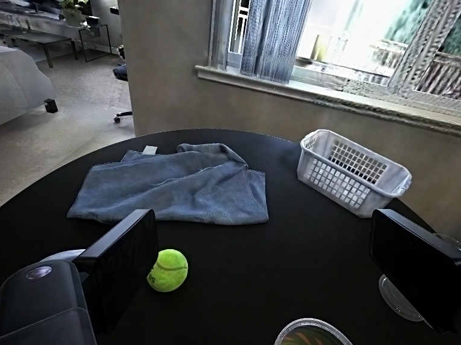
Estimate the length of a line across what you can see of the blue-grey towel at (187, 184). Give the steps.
Physical size ≈ 44.3 cm
Endpoints: (82, 184), (264, 184)
Size in pixels = 264 − 82 = 182 px
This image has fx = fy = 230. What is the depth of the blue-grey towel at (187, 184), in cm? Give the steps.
Distance = focal length × physical size ÷ size in pixels = 230 × 44.3 ÷ 182 = 56.0 cm
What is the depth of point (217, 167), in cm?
63.3
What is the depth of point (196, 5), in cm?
92.1
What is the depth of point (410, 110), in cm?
110.2
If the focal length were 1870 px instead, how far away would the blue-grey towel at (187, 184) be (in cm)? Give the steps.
Distance = focal length × physical size ÷ size in pixels = 1870 × 44.3 ÷ 182 = 455.2 cm
